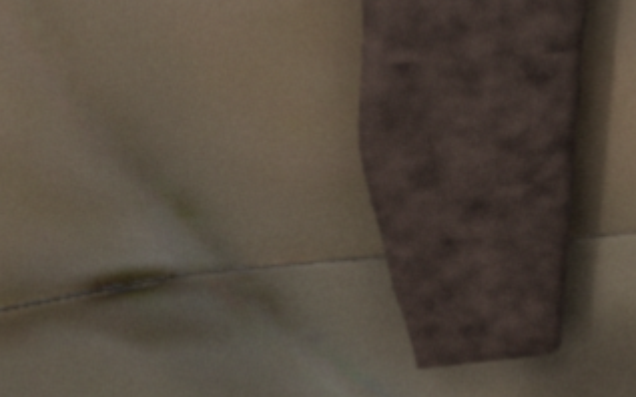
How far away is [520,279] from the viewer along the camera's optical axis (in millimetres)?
135

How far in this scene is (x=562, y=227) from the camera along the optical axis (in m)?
0.13

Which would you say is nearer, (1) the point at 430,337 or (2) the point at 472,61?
(2) the point at 472,61

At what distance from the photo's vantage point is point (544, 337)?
0.14m

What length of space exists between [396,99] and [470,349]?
31 millimetres

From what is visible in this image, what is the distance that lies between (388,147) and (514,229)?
0.051 feet

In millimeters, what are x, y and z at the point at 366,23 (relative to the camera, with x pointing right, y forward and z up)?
(4, 116, 14)

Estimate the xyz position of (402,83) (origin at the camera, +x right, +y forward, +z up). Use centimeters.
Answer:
(0.7, 11.9, 1.0)

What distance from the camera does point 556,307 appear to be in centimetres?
13.8

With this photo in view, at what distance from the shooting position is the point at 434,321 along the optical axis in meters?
0.14

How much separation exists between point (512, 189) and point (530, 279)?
0.038 ft

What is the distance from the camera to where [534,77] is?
120 millimetres

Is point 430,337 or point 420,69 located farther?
point 430,337

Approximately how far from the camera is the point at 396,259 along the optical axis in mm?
133

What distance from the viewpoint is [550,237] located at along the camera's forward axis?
0.432 ft
